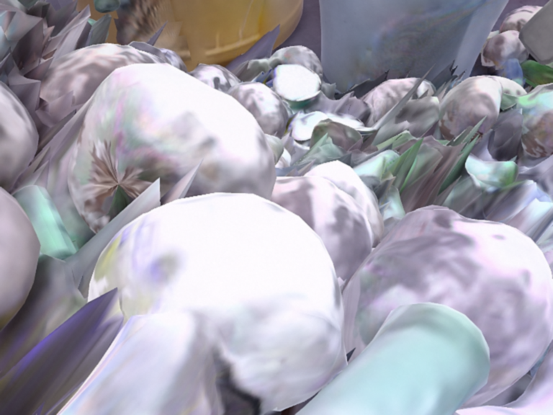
Question: how much farther is the surface at (x=307, y=98) compared to the surface at (x=43, y=213)
Use inches. Format: JSON
Answer: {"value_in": 10.7}

Question: Tell me the distance from the viewpoint to the surface at (x=266, y=196). Use inches. Format: JSON
Answer: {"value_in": 4.5}

Question: Who is nearer to the camera, the surface at (x=420, y=284) or the surface at (x=381, y=57)? Format: JSON
Answer: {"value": "surface at (x=420, y=284)"}

Question: Can you tell if the surface at (x=304, y=392) is closer to the camera than the surface at (x=468, y=76)? Format: JSON
Answer: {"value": true}

Question: Measure the surface at (x=43, y=213) to the surface at (x=381, y=57), straight line. Use inches. Format: JSON
Answer: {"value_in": 13.5}

